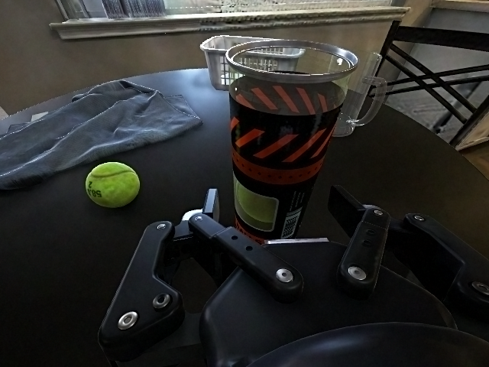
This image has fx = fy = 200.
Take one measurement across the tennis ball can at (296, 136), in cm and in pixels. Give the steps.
Real size ~ 14.5 cm
Endpoints: (291, 39), (302, 220)
Size in pixels = sqrt((302 - 291)**2 + (220 - 39)**2) = 181 px
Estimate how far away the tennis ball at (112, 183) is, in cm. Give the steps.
Real size ~ 6.4 cm
Endpoints: (112, 162), (112, 207)
Size in pixels = 207 - 162 = 45 px
Depth = focal length * real size / size in pixels = 200 * 6.4 / 45 = 28.4 cm
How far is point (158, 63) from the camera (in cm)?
97.6
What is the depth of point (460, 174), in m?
0.366
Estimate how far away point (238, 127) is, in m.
0.130
